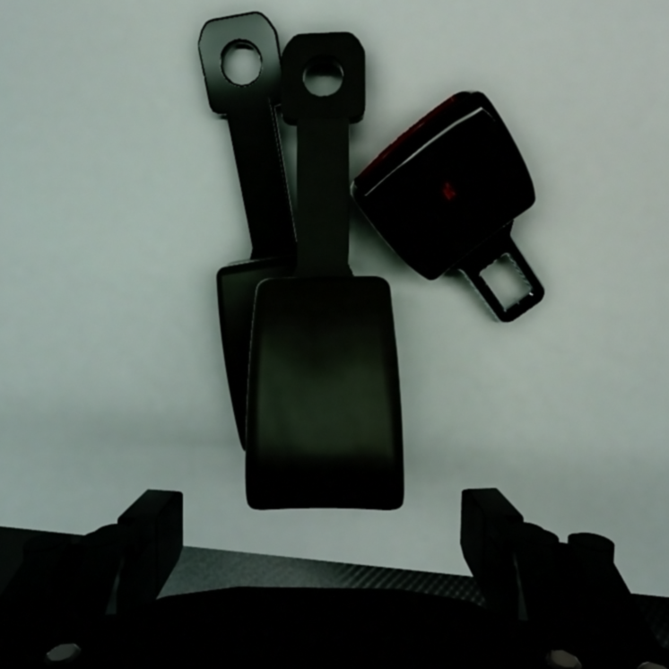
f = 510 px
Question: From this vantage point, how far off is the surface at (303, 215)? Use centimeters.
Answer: 17.0 cm

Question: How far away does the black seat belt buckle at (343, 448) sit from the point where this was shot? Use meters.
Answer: 0.158 m

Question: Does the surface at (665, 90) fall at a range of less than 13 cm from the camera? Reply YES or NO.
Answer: NO

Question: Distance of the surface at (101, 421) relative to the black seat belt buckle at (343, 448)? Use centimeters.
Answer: 13.2 cm

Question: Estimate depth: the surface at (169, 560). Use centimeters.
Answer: 11.9 cm

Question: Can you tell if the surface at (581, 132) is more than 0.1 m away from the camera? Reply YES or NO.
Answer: YES

